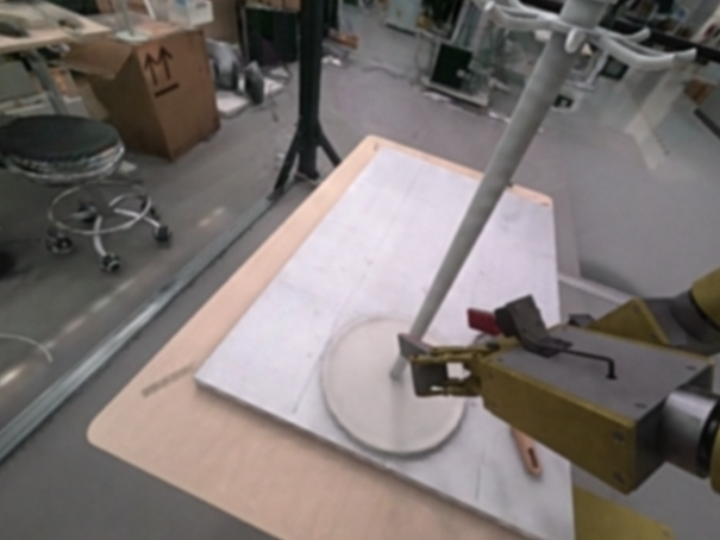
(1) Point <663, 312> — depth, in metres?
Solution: Approx. 0.24 m.
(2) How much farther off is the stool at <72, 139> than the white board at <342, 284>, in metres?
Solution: Approx. 0.51 m.
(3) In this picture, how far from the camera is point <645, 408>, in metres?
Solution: Approx. 0.15 m.
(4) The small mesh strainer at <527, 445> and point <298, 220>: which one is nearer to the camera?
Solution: The small mesh strainer at <527, 445>.
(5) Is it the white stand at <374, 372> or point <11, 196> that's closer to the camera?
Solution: The white stand at <374, 372>.
